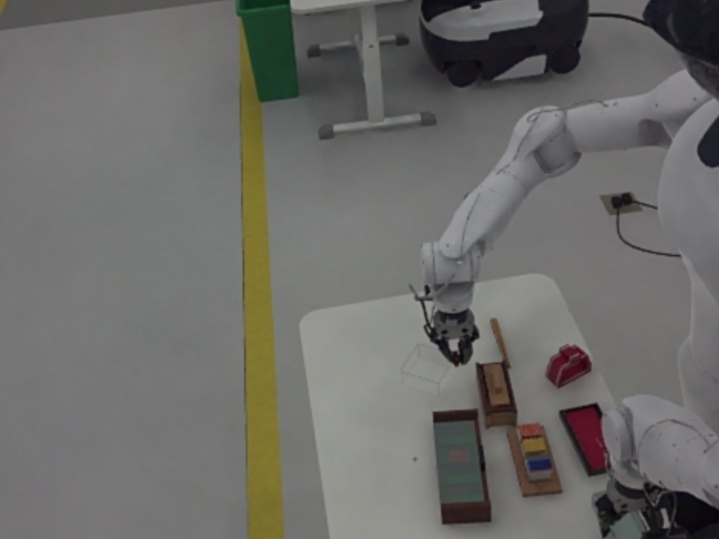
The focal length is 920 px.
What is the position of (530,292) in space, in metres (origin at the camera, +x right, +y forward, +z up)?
(0.391, 2.127, -0.053)

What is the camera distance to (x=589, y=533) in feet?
5.352

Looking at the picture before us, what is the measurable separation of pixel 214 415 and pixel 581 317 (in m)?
1.219

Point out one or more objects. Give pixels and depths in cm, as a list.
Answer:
- clear box (421,364): 198.0 cm
- band (558,366): 187.7 cm
- presser (493,381): 182.9 cm

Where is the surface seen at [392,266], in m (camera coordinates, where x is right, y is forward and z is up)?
(0.117, 3.299, 0.011)

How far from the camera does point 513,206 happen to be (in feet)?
5.616

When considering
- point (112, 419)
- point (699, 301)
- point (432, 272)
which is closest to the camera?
point (699, 301)

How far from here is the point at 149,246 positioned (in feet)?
11.507

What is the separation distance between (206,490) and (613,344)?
1.327 meters

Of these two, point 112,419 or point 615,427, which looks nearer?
point 615,427

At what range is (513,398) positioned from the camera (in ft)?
5.983

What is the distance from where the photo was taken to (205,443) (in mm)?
2739

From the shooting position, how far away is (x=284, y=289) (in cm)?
324.9

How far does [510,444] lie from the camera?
178.4 cm

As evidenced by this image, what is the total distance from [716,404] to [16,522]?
75.64 inches

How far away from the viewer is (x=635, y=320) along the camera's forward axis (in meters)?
2.995

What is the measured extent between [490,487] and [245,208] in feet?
7.047

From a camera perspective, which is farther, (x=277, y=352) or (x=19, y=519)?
(x=277, y=352)
